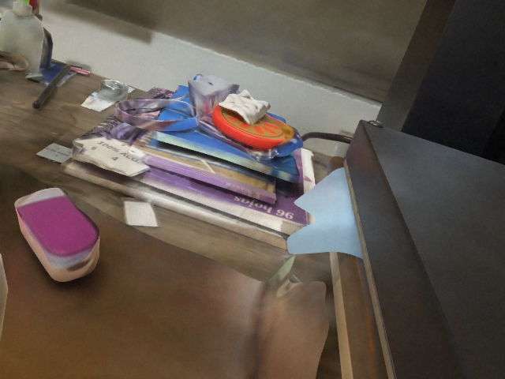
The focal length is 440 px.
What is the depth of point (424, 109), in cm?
40.9
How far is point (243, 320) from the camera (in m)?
0.280
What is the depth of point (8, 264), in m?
0.255
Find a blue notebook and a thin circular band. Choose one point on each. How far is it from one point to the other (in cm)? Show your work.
Blue notebook: at (194, 140), depth ≈ 38.7 cm
Thin circular band: at (140, 122), depth ≈ 37.7 cm
Gap in the image plane ≈ 4.7 cm
Depth gap = 38.7 - 37.7 = 1.0 cm
Straight-line distance = √(gap in the image plane² + depth gap²) = √(4.7² + 1.0²) = 4.8 cm
